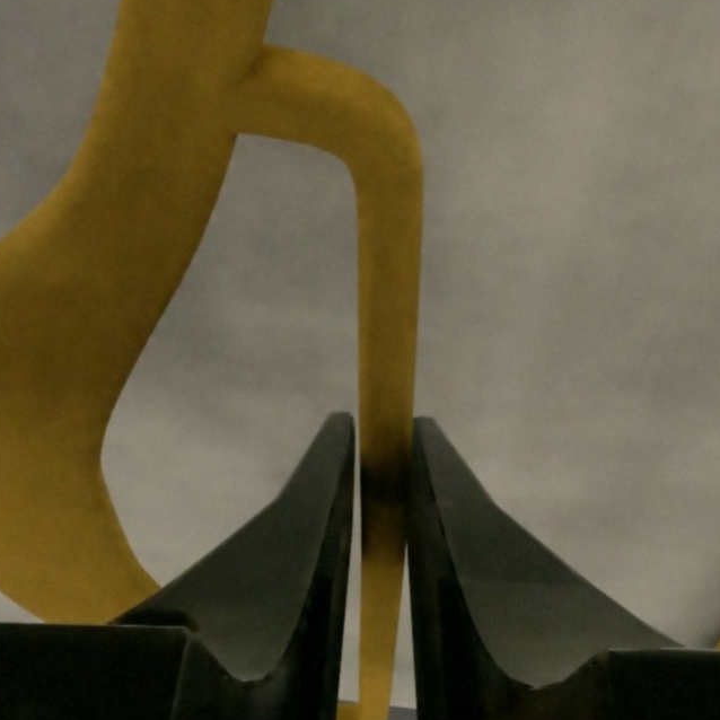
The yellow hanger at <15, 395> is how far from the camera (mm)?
about 118 millimetres
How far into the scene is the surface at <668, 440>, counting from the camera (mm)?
about 228 millimetres
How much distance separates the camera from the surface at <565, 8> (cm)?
about 14.4 centimetres
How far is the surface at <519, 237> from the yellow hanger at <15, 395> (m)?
about 0.098 metres
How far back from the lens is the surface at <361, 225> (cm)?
about 9.2 centimetres
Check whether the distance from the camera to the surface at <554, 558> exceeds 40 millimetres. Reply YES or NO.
YES
